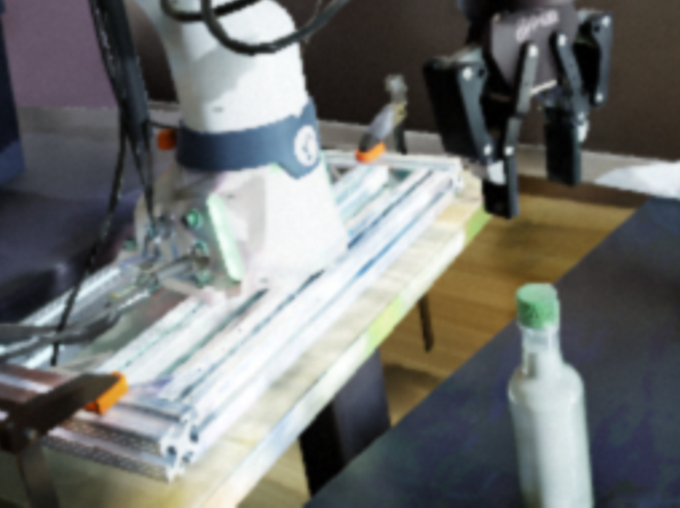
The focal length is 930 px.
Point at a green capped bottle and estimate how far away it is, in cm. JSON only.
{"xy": [542, 426], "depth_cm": 57.9}
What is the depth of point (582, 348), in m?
0.800
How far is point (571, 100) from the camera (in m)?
0.551
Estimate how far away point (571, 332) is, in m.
0.825
